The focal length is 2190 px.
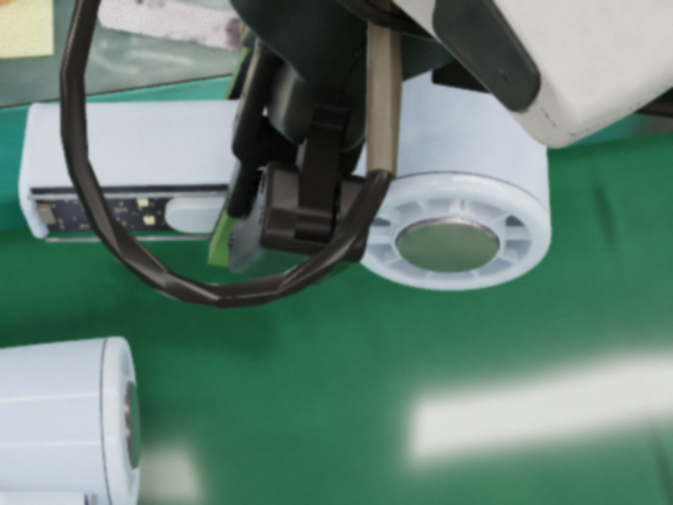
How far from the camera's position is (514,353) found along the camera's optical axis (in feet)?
2.565

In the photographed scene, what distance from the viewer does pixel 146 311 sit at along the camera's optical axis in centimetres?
78.8

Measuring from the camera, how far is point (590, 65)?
466 mm

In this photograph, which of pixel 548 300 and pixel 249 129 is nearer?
pixel 249 129

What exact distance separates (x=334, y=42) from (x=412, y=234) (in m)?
0.115

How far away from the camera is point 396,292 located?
0.793 meters

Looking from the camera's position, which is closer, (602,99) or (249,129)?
(602,99)

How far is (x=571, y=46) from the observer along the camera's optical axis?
1.524 ft

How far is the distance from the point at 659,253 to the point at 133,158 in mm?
238

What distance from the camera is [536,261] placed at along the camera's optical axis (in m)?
0.642

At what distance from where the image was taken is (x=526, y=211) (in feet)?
2.028

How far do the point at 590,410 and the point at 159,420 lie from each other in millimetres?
152

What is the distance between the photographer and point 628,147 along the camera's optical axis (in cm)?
82.1

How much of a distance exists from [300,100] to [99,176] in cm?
11.3

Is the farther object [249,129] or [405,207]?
[405,207]

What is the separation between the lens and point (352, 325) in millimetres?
786

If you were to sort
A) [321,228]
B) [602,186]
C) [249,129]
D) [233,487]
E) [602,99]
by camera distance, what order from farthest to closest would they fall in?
[602,186] → [233,487] → [249,129] → [321,228] → [602,99]

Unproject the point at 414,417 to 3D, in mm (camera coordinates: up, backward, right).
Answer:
(-58, -770, 27)

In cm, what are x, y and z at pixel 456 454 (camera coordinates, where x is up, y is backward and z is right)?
(-7.0, -76.4, 4.2)

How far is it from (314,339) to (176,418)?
0.057 meters

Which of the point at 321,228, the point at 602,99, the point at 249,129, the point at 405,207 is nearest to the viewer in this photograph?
the point at 602,99

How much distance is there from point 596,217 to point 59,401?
219 mm

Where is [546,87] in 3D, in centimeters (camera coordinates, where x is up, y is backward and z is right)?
(3.5, -46.5, 4.5)
